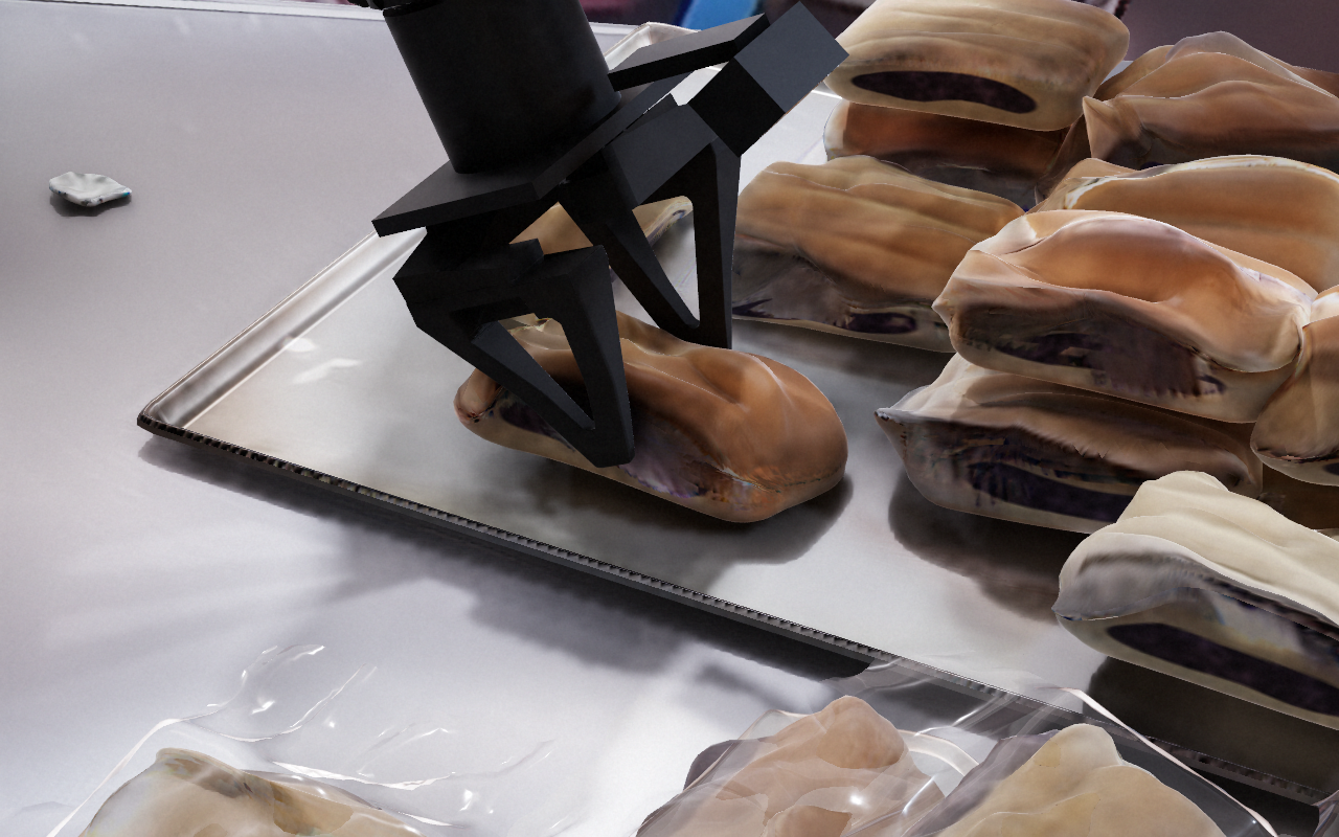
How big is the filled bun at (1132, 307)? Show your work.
Actual size ≈ 11.0 cm
Edges: (955, 268), (1303, 345)
Apparent size = √((1303 − 955)² + (345 − 268)²) = 356 px
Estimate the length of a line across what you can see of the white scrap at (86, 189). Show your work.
Actual size ≈ 3.1 cm
Edges: (49, 186), (130, 194)
Apparent size = √((130 − 49)² + (194 − 186)²) = 81 px
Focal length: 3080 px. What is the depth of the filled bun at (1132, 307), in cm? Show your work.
Distance from the camera = focal length × actual size ÷ apparent size = 3080 × 11.0 ÷ 356 = 95.2 cm
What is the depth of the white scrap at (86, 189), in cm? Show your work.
Distance from the camera = focal length × actual size ÷ apparent size = 3080 × 3.1 ÷ 81 = 117.9 cm
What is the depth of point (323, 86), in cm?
124.0
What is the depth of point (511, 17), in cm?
92.1
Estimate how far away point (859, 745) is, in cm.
81.0
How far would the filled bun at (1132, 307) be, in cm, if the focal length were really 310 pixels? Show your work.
Distance from the camera = focal length × actual size ÷ apparent size = 310 × 11.0 ÷ 356 = 9.6 cm
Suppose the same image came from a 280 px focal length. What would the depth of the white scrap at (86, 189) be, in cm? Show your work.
Distance from the camera = focal length × actual size ÷ apparent size = 280 × 3.1 ÷ 81 = 10.7 cm
